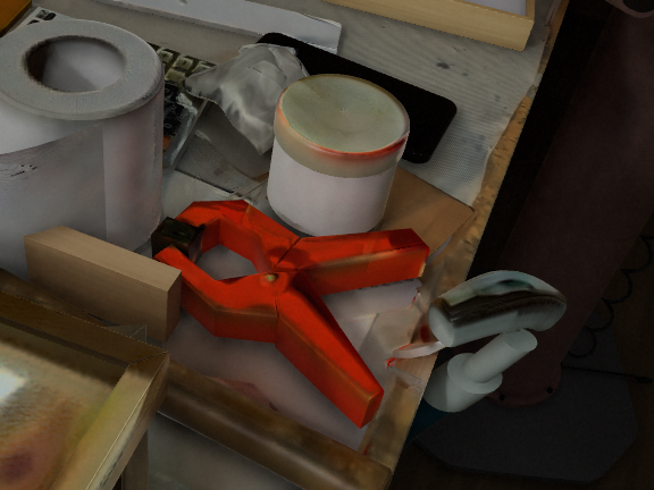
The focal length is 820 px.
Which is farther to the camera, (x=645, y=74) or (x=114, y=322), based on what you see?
(x=645, y=74)

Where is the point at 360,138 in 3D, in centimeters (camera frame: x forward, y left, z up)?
(43.9, -1.8, 5.7)

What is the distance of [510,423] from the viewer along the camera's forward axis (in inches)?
57.26

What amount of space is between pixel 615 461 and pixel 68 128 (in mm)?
1312

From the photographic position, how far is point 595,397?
1.526 meters

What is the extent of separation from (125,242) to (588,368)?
1.312 m

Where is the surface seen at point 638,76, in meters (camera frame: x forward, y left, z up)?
(1.020, -0.390, 0.211)

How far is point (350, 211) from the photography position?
459 millimetres

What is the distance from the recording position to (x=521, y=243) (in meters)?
1.292

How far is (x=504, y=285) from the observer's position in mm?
410

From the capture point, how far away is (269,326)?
40.4cm

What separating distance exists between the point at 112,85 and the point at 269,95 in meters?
0.134

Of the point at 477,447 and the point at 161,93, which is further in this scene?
the point at 477,447

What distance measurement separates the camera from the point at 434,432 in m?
1.416

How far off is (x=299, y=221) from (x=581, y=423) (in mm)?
1168

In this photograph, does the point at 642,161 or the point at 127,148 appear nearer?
the point at 127,148

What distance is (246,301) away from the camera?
405 mm
